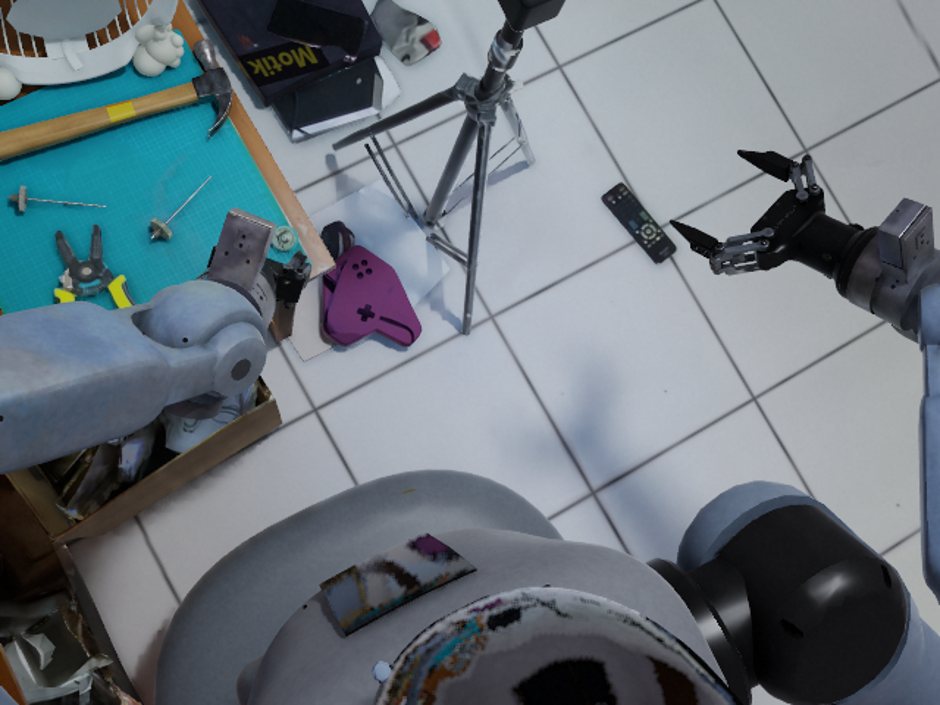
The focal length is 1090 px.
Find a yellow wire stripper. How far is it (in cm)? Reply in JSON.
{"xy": [74, 279], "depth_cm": 113.2}
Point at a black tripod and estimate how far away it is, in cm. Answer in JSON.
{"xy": [508, 38], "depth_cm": 105.2}
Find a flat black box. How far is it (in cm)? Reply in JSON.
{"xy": [307, 65], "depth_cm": 160.8}
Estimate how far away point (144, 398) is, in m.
0.777
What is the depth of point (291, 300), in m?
1.046
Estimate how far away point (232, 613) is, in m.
1.266
